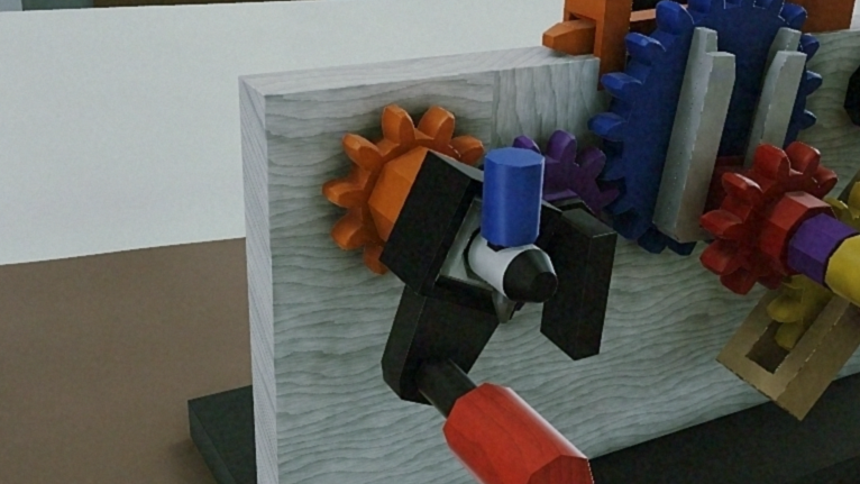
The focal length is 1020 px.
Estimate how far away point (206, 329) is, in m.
0.576
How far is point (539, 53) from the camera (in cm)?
36.3
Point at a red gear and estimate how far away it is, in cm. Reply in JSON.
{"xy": [742, 252], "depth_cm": 35.6}
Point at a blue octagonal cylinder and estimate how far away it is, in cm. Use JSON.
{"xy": [509, 212], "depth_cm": 27.0}
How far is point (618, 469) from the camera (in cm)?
43.5
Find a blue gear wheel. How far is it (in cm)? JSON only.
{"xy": [665, 117], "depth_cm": 36.6}
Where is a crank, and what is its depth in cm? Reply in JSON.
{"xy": [537, 474], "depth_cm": 24.4}
